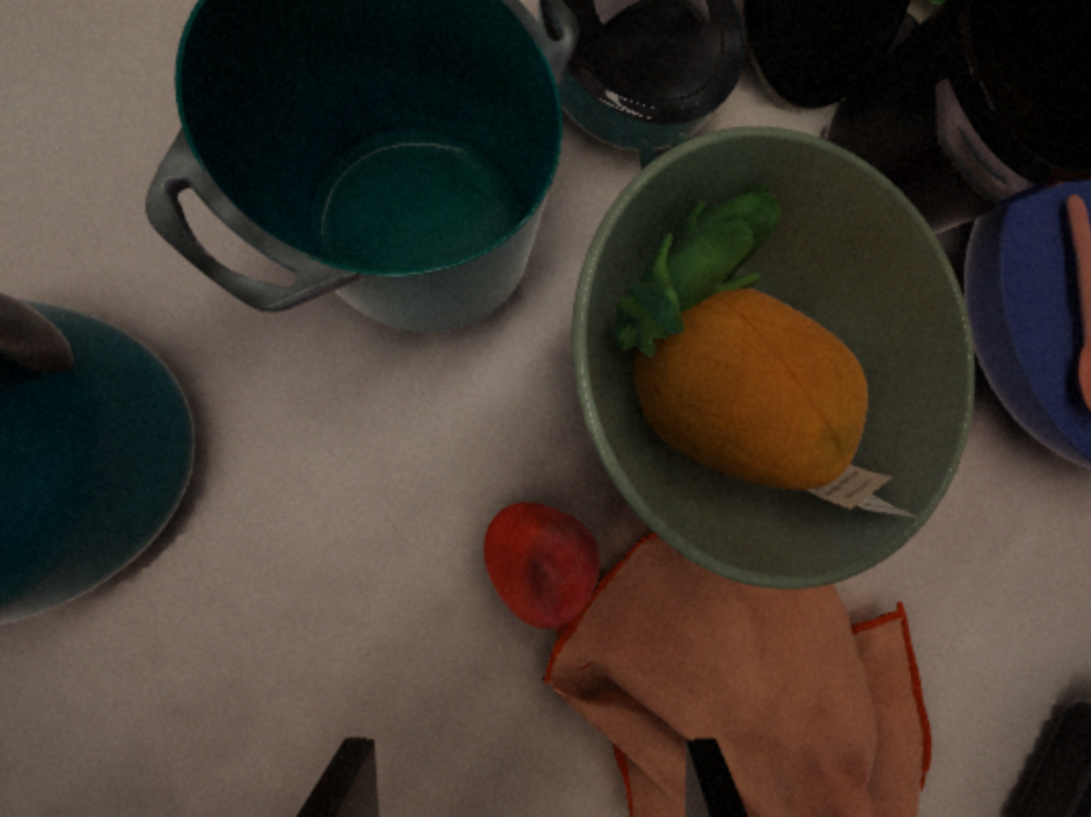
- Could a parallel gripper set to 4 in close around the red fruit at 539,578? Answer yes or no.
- yes
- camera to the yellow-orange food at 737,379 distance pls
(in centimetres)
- 14.3 cm
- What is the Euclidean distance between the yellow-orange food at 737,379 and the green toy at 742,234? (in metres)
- 0.052 m
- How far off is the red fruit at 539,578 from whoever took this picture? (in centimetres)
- 15.3 cm
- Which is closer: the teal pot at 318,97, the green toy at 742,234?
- the green toy
